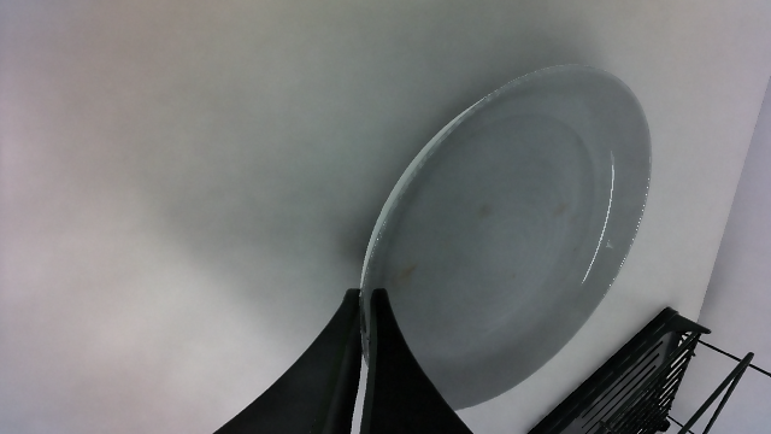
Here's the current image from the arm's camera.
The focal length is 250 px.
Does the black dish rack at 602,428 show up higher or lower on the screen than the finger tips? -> lower
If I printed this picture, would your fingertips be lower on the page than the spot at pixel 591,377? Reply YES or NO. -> NO
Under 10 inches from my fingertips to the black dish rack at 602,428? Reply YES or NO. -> NO
